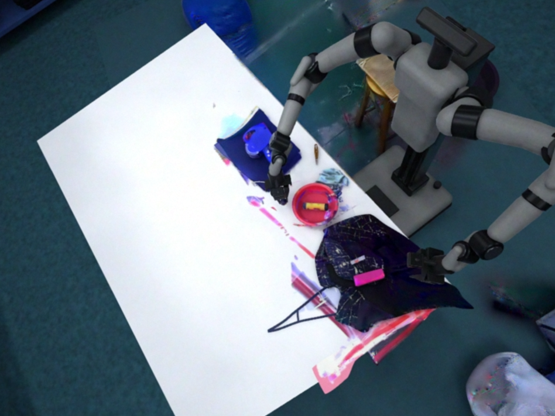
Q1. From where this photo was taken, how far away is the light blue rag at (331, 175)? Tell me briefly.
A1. Looks like 1.48 m.

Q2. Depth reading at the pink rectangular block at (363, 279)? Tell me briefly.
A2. Estimated at 1.30 m.

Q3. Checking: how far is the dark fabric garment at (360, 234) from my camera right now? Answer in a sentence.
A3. It's 1.39 m away.

